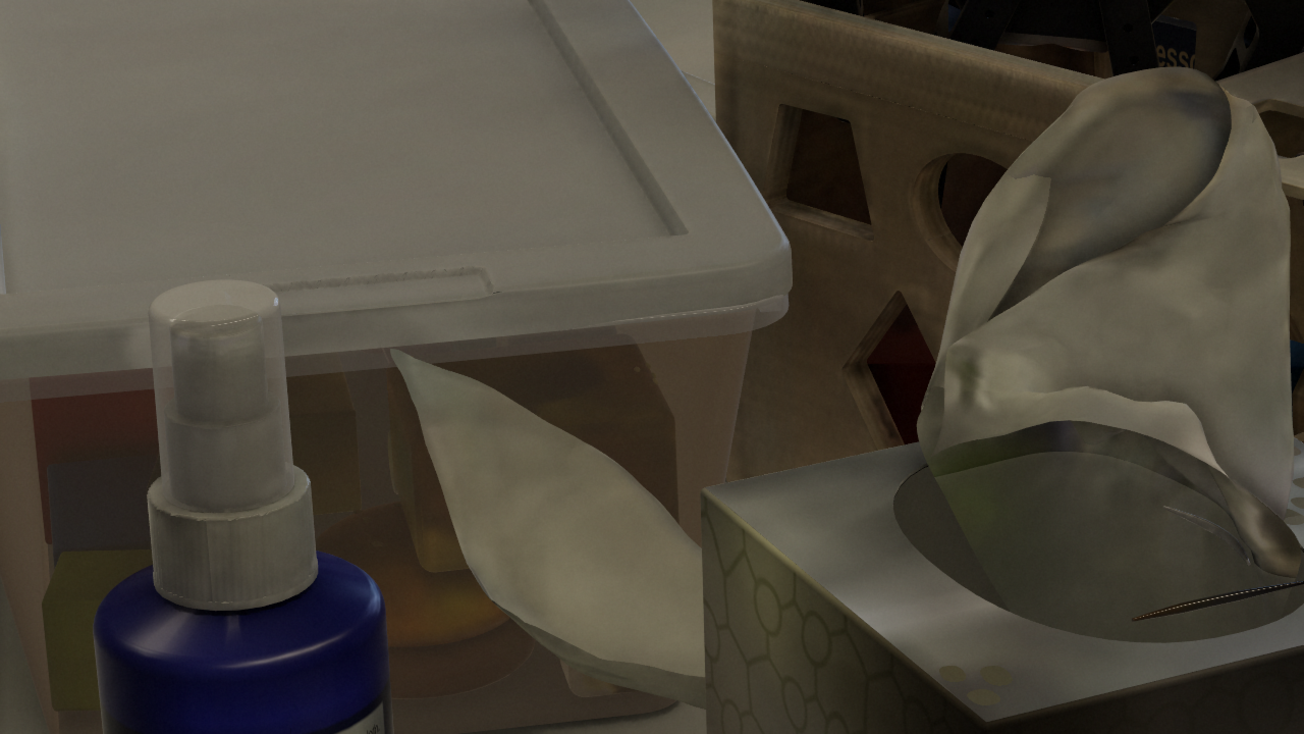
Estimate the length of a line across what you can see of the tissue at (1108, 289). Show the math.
True size ≈ 6.2 cm
Opposite edges: (960, 251), (1289, 336)
Size in pixels = √((1289 - 960)² + (336 - 251)²) = 340 px
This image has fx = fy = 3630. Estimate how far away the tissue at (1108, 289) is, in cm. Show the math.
Depth = focal length × true size / size in pixels = 3630 × 6.2 / 340 = 66.2 cm
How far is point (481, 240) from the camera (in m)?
0.85
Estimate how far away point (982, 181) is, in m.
1.04
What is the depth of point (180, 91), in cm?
97.4
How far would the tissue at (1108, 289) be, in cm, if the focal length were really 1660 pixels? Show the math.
Depth = focal length × true size / size in pixels = 1660 × 6.2 / 340 = 30.3 cm
